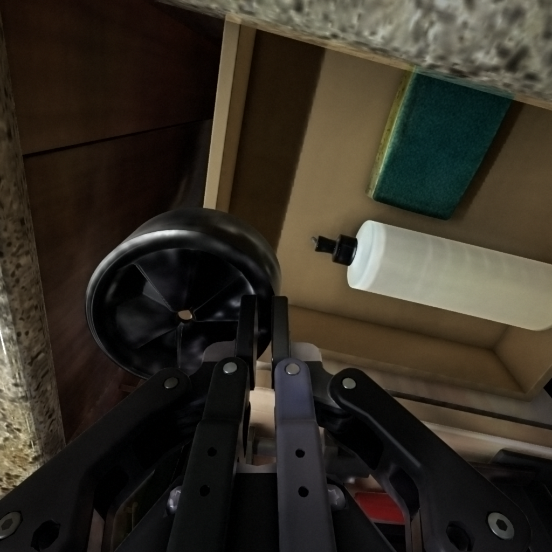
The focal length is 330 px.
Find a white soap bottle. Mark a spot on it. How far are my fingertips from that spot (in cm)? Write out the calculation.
Where the fingertips would meet: pixel (265, 310), depth ≈ 15.5 cm
White soap bottle: pixel (472, 287), depth ≈ 26.8 cm
Ahead = object depth − fingertip depth = 26.8 − 15.5 = 11.3 cm
Right of the fingertips ≈ 16.6 cm
Down from the fingertips ≈ -0.7 cm
Straight-line distance = √(ahead² + right² + down²) = √(11.3² + 16.6² + (-0.7)²) = 20.1 cm
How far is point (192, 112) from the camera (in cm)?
61.3
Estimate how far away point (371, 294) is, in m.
0.35
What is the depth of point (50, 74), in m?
0.25
